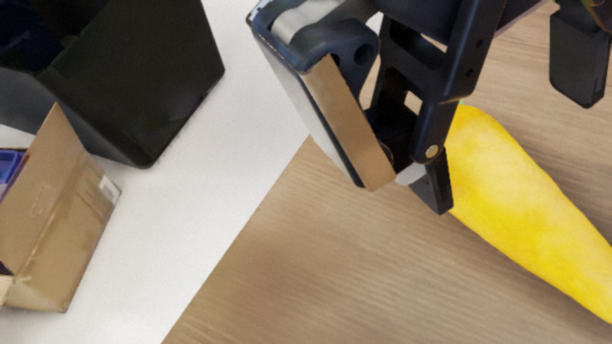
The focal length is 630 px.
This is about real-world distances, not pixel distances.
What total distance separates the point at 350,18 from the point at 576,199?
6.42 inches

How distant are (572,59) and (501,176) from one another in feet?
0.165

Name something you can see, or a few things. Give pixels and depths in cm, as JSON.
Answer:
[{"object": "cardboard box", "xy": [41, 199], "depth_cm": 113.0}]

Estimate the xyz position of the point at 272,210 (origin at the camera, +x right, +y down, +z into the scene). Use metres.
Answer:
(-0.017, 0.019, 0.313)

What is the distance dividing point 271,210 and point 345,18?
167 millimetres

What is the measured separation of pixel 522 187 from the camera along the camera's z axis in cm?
24.4

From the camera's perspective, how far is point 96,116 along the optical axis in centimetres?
119.4

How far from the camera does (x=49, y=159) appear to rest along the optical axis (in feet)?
3.741

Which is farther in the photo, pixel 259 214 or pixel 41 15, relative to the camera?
pixel 41 15

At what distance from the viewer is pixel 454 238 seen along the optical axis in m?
0.276

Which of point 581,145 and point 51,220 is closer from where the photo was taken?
point 581,145

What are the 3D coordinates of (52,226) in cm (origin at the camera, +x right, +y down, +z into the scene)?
(-46.8, 10.1, 116.2)

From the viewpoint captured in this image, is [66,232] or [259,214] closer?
[259,214]

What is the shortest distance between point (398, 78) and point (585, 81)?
7.9 cm

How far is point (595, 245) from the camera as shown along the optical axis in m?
0.233

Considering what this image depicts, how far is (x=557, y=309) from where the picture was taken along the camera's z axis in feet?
0.807

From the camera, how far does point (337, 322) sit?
268 millimetres

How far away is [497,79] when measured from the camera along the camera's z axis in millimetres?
323
